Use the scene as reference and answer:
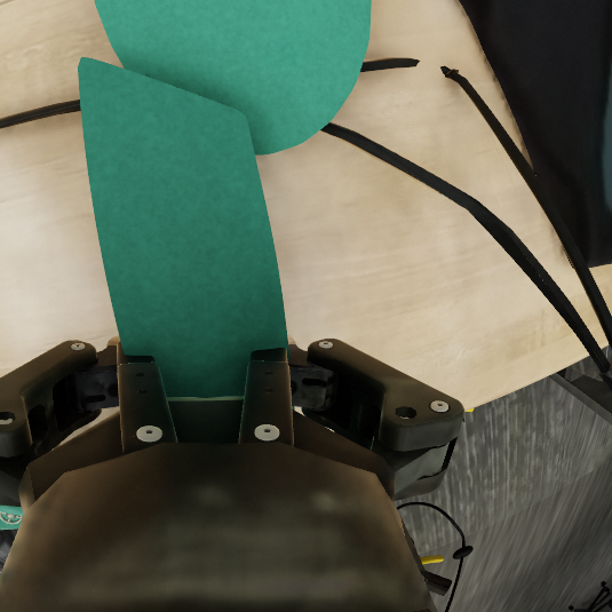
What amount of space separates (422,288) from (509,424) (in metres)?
1.869

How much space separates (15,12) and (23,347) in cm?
16.1

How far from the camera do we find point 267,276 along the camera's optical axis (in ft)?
0.462

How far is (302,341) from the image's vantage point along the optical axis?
225 mm

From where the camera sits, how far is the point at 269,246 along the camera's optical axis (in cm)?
13.9

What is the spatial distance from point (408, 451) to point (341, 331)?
11.6cm

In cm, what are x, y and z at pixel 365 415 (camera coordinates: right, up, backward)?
(1.9, -3.4, -14.0)

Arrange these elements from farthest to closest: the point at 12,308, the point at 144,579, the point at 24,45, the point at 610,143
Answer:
the point at 610,143
the point at 12,308
the point at 24,45
the point at 144,579

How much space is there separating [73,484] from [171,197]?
90 millimetres

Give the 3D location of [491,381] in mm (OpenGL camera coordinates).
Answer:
(114, -50, -268)

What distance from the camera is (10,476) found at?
86mm

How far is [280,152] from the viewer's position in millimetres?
189

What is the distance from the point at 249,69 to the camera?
13.9 centimetres

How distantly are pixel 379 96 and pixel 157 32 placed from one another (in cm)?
10.5

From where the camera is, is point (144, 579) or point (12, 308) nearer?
point (144, 579)

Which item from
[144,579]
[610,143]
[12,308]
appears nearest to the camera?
[144,579]

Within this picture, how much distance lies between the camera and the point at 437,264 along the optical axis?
0.747 feet

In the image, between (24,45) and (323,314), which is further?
(323,314)

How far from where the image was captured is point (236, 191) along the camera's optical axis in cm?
13.1

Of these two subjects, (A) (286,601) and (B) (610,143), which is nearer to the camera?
(A) (286,601)

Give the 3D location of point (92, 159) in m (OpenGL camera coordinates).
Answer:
(-0.061, 0.041, -0.115)

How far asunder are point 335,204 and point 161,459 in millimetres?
162

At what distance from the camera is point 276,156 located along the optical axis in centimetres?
18.9
